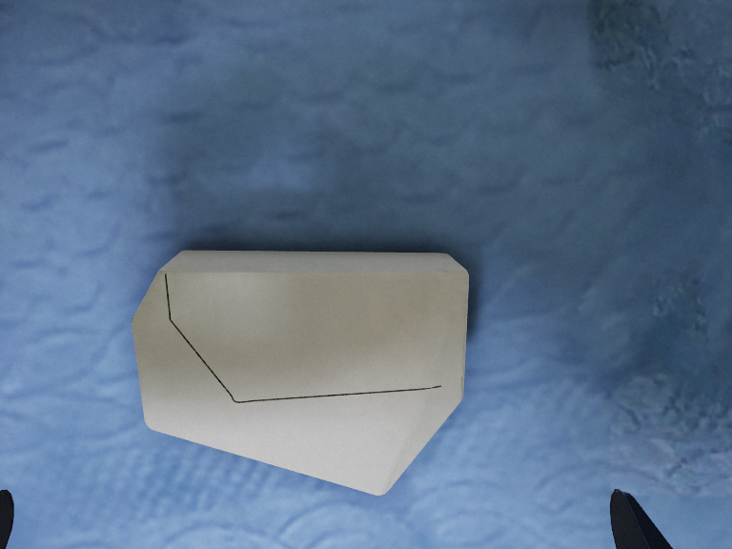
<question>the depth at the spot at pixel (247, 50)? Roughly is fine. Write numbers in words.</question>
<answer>Fourteen centimetres.</answer>
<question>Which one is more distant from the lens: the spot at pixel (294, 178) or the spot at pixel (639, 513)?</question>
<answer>The spot at pixel (294, 178).</answer>
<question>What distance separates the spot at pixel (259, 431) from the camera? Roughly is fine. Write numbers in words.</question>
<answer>Fourteen centimetres.</answer>
